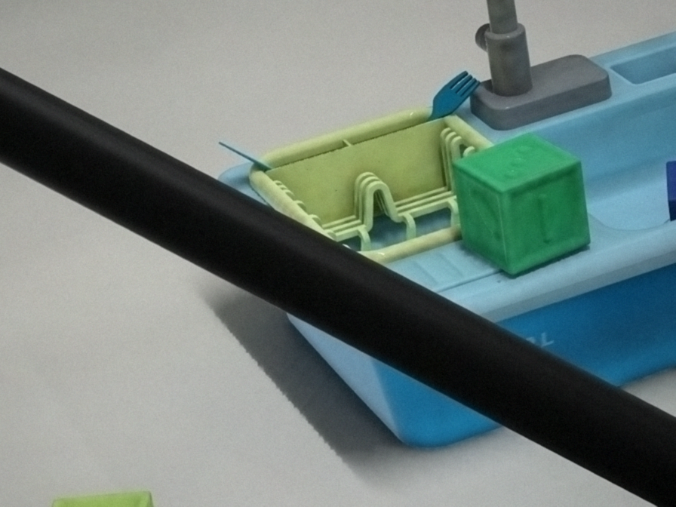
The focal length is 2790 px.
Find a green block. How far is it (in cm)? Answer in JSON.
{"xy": [500, 193], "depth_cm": 154.7}
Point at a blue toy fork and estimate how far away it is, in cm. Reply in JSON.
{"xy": [448, 97], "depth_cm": 177.1}
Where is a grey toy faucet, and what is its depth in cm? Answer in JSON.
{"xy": [539, 85], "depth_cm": 176.9}
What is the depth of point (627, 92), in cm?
177.5
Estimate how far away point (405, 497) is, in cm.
156.7
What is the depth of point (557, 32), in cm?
212.9
